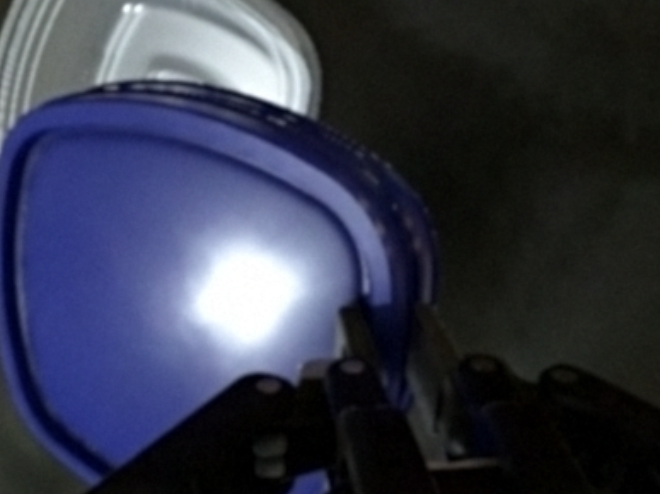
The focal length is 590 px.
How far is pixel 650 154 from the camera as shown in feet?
0.788

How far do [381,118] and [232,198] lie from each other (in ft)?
0.414

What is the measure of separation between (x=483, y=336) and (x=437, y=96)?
0.391 feet

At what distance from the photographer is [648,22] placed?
0.225 m

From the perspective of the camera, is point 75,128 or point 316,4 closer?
point 75,128

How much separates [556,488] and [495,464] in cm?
1.9

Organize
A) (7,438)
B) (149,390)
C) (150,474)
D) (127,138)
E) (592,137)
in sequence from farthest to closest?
1. (7,438)
2. (592,137)
3. (149,390)
4. (127,138)
5. (150,474)

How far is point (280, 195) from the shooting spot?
16.9 cm

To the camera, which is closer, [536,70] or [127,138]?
[127,138]

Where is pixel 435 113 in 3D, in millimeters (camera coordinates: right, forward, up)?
(49, 270, 62)

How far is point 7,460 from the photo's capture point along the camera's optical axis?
476mm

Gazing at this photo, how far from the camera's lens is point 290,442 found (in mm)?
117

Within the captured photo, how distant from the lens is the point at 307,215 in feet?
0.552

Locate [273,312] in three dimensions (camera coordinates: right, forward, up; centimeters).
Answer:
(-1.7, 18.1, -2.0)

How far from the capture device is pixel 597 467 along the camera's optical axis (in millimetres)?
123

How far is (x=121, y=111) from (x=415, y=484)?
5.54 inches

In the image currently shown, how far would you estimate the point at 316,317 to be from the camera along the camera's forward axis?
0.578ft

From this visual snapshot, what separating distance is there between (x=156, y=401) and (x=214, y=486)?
121 millimetres

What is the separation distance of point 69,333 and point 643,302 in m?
0.258

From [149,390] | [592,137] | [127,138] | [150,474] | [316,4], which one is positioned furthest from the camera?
[316,4]

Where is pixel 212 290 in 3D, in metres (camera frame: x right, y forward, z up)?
(-0.038, 0.187, -0.014)

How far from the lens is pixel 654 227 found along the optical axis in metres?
0.248

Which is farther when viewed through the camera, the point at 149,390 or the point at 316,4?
the point at 316,4
